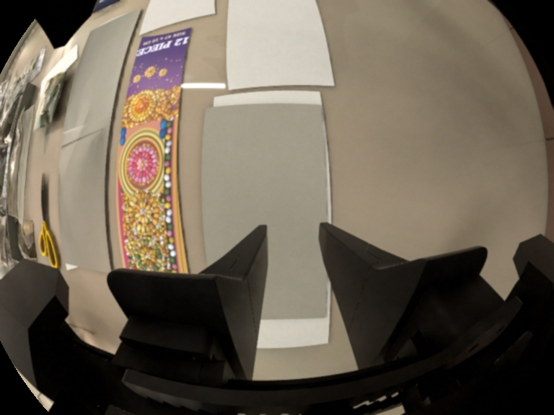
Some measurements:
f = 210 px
Answer this for the image: pixel (463, 67) closer to the camera than pixel (331, 252)? -> no
Depth to the purple orange printed card near (141, 215), please. Report lengths in centimeters. Digits only. -> 22.6
how far is the flat grey panel near (110, 56) from the purple orange printed card near (141, 215) in real life
Report lengths in centimeters. Digits only. -> 28.0
